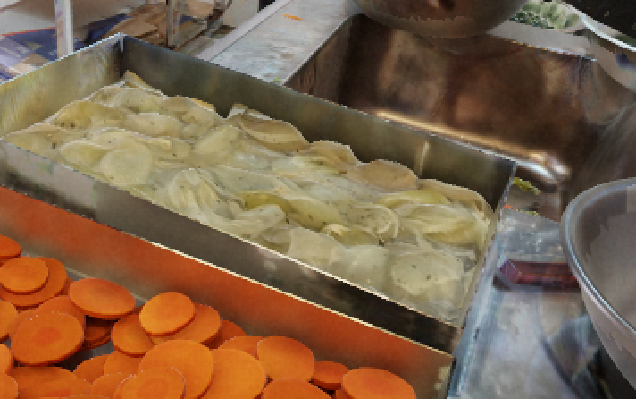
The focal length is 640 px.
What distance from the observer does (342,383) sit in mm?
315

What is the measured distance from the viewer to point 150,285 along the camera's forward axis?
368 mm

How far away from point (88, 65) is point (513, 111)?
2.129ft

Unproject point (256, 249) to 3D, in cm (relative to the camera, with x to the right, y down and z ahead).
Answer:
(-3.6, 2.8, 35.7)

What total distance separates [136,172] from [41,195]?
0.238 ft

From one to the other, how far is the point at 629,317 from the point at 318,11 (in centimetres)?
62.7

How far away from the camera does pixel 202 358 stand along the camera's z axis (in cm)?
30.8

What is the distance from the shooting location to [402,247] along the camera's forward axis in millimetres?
446

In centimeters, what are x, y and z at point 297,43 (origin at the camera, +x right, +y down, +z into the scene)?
(-2.9, -18.9, 80.4)

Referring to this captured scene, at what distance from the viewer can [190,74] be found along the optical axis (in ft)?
1.875

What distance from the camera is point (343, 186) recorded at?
1.651 ft

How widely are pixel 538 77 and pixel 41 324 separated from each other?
0.816 m

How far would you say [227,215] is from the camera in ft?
1.462

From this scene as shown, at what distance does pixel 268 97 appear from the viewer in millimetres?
554

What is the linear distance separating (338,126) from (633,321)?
0.256 meters

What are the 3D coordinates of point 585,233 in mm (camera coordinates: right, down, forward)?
(165, 22, 425)

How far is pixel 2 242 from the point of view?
376 mm

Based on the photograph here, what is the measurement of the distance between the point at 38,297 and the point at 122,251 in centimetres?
5.4
